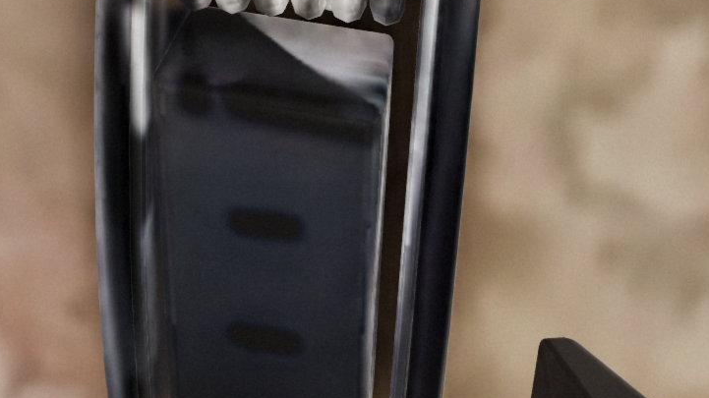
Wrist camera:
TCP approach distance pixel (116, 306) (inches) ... 0.8
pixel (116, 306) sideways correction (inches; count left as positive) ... +0.5
